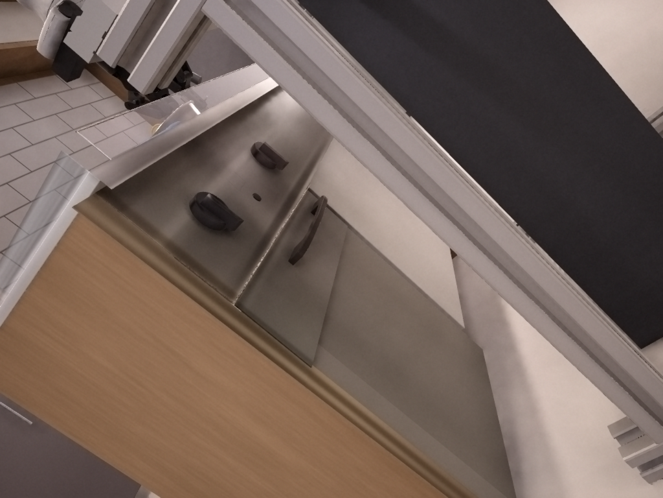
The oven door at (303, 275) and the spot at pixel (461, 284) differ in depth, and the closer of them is the oven door at (303, 275).
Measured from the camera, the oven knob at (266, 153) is 610 mm away.
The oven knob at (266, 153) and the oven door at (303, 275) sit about 194 mm from each other.
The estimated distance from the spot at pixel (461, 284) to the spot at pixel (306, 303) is 545 mm.
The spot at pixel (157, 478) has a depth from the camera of 510 mm.
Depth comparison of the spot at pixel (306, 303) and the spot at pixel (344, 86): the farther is the spot at pixel (306, 303).
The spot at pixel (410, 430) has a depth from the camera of 461 mm.
